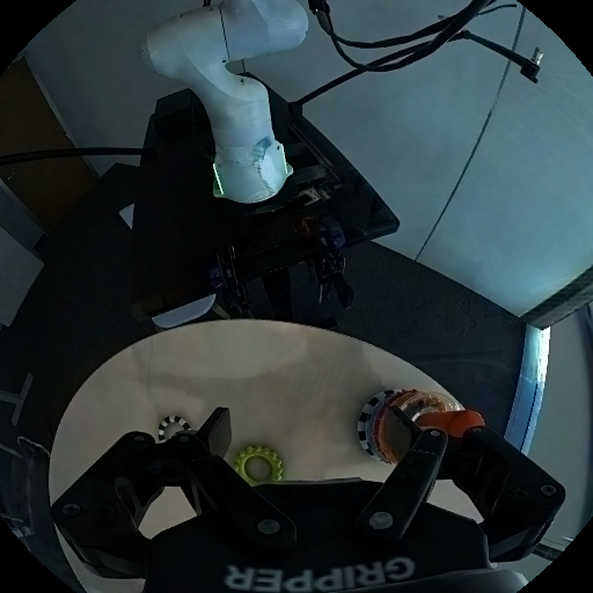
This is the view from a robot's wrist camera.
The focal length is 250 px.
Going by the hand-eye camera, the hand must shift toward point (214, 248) up.
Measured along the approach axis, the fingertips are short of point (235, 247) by 14.0 inches.
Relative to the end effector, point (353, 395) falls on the right.
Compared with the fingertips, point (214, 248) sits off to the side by 6.9 inches to the left.
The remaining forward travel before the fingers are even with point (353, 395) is 7.9 inches.
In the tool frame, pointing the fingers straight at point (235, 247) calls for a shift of 5.1 inches to the left and 7.2 inches up.
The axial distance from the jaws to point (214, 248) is 14.1 inches.
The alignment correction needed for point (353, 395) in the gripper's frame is 3.0 inches to the right and 2.5 inches down.
